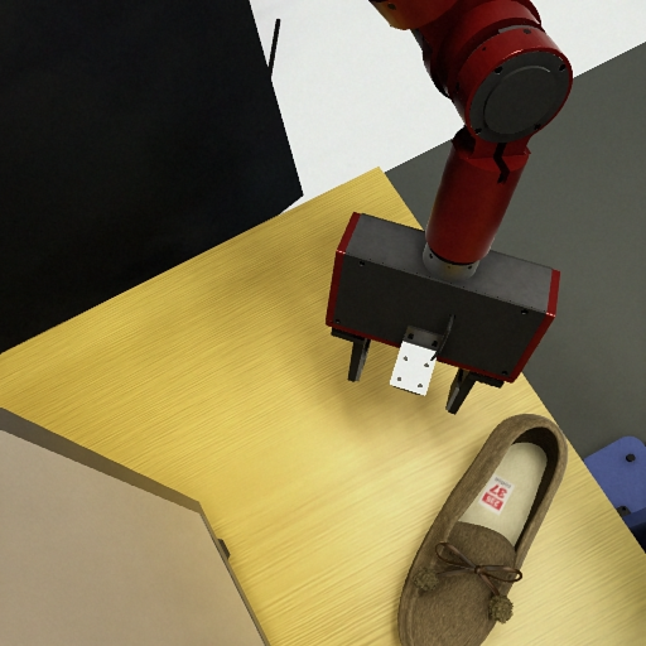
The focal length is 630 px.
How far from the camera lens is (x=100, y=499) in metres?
0.336

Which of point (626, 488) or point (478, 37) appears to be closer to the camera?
point (478, 37)

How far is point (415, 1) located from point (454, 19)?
0.042 metres

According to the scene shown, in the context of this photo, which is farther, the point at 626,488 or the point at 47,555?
the point at 626,488

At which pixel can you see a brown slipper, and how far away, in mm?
[492,533], 549 mm

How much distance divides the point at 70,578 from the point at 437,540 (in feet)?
1.284

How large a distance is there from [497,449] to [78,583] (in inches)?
16.18

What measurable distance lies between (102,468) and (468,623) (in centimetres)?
35.1

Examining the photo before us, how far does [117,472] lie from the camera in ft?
1.277

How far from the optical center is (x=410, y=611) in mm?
558

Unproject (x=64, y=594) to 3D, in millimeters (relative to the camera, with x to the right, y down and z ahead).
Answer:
(-99, 105, 244)

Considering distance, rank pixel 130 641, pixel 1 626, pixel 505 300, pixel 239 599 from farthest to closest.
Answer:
1. pixel 239 599
2. pixel 505 300
3. pixel 130 641
4. pixel 1 626

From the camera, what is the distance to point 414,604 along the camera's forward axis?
22.00 inches

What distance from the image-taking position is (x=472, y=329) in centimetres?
44.3

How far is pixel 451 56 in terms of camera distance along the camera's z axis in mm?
330

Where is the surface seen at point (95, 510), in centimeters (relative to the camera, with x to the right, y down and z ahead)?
(-11.5, 9.5, 32.1)

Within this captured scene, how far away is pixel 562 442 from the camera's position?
55.8cm

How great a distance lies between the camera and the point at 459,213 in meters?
0.372
